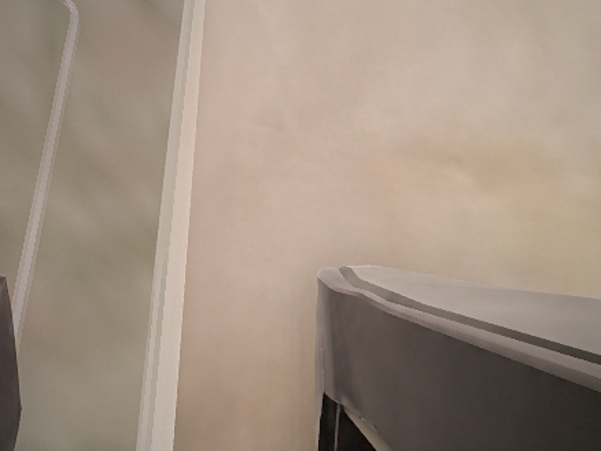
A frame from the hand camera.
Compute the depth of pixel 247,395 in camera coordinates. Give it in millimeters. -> 99 millimetres.
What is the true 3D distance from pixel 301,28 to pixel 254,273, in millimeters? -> 41 millimetres.
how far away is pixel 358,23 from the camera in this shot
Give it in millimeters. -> 126 millimetres.
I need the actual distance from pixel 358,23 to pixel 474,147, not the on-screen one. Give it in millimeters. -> 26 millimetres.
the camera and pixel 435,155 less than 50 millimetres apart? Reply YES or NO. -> NO.
